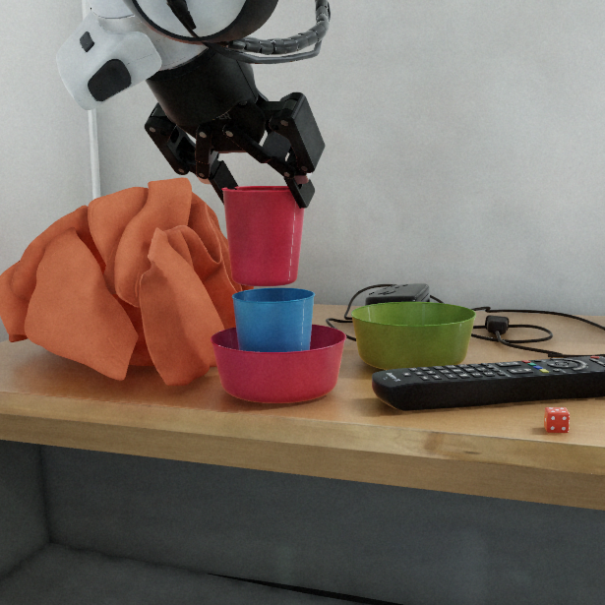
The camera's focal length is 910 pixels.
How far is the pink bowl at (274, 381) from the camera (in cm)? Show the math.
Real size ≈ 10.5 cm
Edge pixels: (217, 366), (341, 362)
Size in the image = √((341 - 217)² + (366 - 362)²) = 124 px
Distance from the camera = focal length · real size / size in the image = 910 · 10.5 / 124 = 77.1 cm
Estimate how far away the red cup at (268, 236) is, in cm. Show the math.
Real size ≈ 6.3 cm
Edge pixels: (227, 236), (301, 236)
Size in the image = 301 - 227 = 74 px
Distance from the camera = focal length · real size / size in the image = 910 · 6.3 / 74 = 77.5 cm
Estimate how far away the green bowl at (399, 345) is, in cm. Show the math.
Real size ≈ 10.7 cm
Edge pixels: (356, 338), (472, 330)
Size in the image = √((472 - 356)² + (338 - 330)²) = 116 px
Distance from the camera = focal length · real size / size in the image = 910 · 10.7 / 116 = 83.9 cm
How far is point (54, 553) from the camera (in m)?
1.043
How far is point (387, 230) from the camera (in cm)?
119.4
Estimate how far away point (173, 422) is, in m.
0.771
